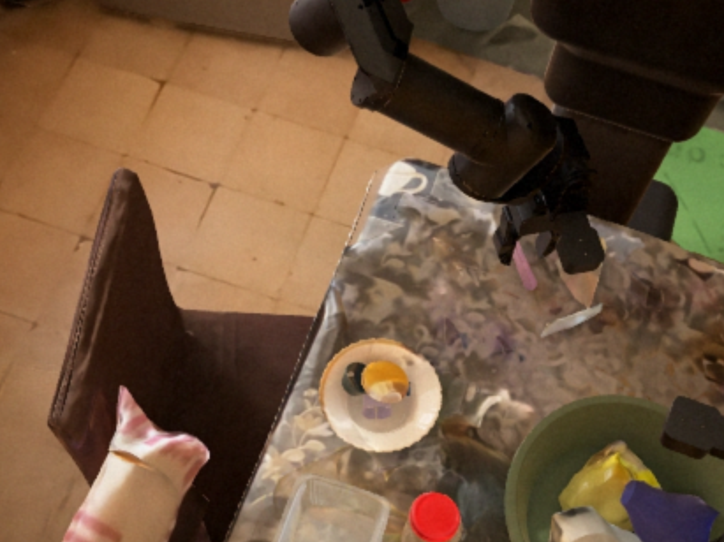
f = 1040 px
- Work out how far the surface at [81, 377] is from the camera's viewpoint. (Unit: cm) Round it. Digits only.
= 125
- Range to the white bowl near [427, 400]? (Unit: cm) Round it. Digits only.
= 134
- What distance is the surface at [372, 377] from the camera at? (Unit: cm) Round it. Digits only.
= 134
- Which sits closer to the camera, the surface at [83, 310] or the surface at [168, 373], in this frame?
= surface at [83, 310]
